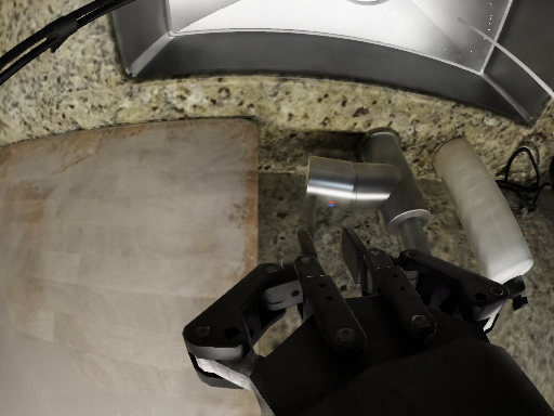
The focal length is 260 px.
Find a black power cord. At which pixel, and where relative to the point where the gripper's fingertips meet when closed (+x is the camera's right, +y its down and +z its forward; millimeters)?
[536, 186], offset (440, -62, 133)

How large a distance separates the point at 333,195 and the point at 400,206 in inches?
2.35

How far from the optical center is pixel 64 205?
185 mm

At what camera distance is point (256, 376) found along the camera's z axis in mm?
65

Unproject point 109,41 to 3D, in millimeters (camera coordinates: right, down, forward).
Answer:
(-144, -143, 159)

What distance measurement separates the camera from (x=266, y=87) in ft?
0.707

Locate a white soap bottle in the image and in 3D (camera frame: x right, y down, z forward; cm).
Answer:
[486, 224], at (20.7, 1.7, 19.9)

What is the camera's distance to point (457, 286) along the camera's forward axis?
3.65 inches

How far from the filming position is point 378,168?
0.223m

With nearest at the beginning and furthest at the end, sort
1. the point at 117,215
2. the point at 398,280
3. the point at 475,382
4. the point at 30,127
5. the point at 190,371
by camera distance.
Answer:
the point at 475,382 → the point at 398,280 → the point at 190,371 → the point at 117,215 → the point at 30,127

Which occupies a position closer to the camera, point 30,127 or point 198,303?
point 198,303

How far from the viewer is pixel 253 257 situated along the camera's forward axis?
18.1cm

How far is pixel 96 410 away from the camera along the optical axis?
119mm

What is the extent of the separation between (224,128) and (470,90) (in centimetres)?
31.2

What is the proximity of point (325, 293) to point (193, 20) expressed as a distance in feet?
1.176

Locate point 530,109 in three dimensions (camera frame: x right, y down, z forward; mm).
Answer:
(371, -143, 230)

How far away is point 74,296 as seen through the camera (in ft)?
0.505

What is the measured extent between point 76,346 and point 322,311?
0.193m

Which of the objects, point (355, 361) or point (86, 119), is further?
point (86, 119)
